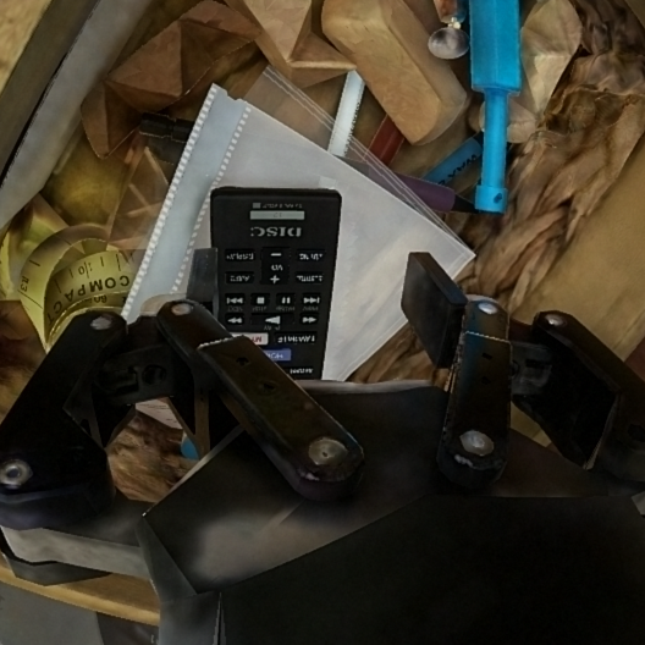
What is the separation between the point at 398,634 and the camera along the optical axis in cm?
4.0

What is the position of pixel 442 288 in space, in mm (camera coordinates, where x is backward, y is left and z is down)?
(-149, -34, -9)

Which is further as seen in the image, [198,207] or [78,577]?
[198,207]

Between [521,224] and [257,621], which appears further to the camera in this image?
[521,224]

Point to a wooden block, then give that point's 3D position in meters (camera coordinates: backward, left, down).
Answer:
(380, 12), at (-0.161, -0.023, -0.105)

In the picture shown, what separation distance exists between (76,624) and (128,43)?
39.1 cm

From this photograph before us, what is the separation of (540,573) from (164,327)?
0.095 m

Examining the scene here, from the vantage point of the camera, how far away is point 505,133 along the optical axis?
0.196 m

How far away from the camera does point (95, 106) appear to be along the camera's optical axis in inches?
6.25

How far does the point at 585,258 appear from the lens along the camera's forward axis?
0.573ft

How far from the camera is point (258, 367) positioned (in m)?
0.098

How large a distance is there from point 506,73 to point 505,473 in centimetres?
15.8

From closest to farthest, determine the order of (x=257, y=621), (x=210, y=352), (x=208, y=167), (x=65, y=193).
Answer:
(x=257, y=621) → (x=210, y=352) → (x=208, y=167) → (x=65, y=193)

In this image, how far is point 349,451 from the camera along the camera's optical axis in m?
0.081

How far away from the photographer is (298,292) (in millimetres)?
195

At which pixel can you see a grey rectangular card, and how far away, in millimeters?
(66, 94), 127 millimeters

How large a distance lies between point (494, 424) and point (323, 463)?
32 mm

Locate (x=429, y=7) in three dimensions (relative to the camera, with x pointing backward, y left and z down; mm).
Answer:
(-190, -48, -127)

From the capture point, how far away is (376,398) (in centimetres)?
10.4
